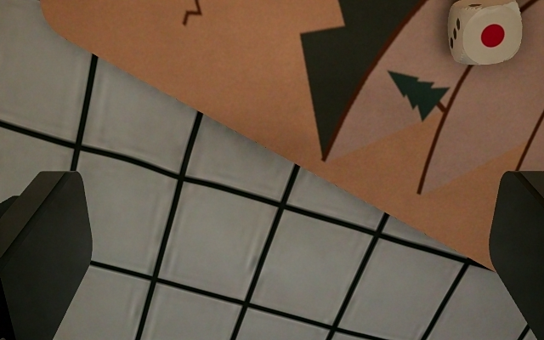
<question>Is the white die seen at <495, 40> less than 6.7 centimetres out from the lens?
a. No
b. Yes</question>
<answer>a</answer>
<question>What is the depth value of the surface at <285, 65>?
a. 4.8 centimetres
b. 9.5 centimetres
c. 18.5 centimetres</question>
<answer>c</answer>
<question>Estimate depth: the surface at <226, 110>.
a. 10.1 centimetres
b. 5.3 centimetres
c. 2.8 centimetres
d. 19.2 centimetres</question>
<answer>d</answer>
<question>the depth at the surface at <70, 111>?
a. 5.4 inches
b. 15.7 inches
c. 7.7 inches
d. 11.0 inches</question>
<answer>c</answer>
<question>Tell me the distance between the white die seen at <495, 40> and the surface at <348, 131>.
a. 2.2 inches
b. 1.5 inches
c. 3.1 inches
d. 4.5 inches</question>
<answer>a</answer>
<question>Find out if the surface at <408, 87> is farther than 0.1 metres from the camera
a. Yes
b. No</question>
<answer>a</answer>
